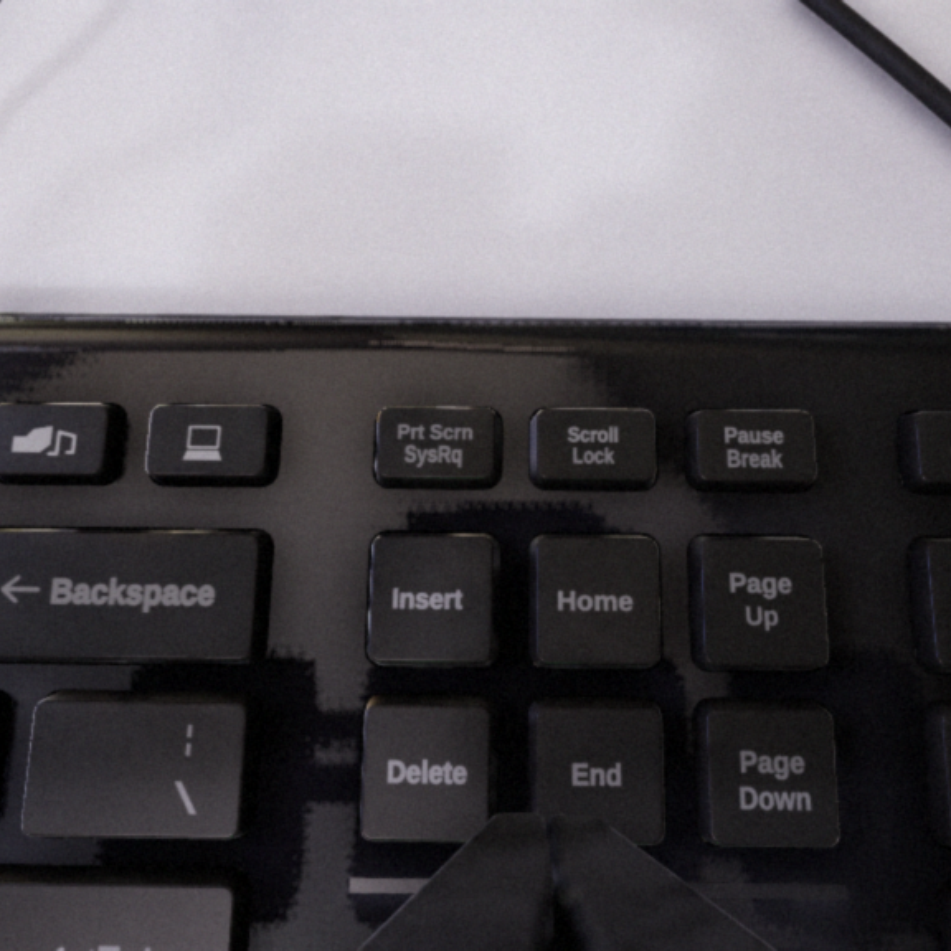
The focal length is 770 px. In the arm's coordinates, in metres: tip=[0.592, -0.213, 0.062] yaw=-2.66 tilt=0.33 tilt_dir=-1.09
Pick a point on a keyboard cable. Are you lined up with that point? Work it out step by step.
Keyboard cable: pixel (862, 28)
Spot straight below the gripper: (532, 833)
Offset right in the picture ≈ 0.058 m
Offset up in the picture ≈ 0.126 m
Picture right, in the arm's axes = (cos(yaw), sin(yaw)) = (cos(-2.66), sin(-2.66)) = (-0.886, -0.463)
Picture up, in the arm's axes = (-sin(yaw), cos(yaw)) = (0.463, -0.886)
Move = offset right · picture right + offset up · picture up = 0.058 · (-0.886, -0.463) + 0.126 · (0.463, -0.886) = (0.007, -0.138) m
Target = tip + move = (0.592, -0.213) + (0.007, -0.138) = (0.599, -0.351) m
Distance to move = √(0.007² + (-0.138)²) = 0.138 m
Lined up (within 0.02 m)? 0.138 ≥ 0.02, so no
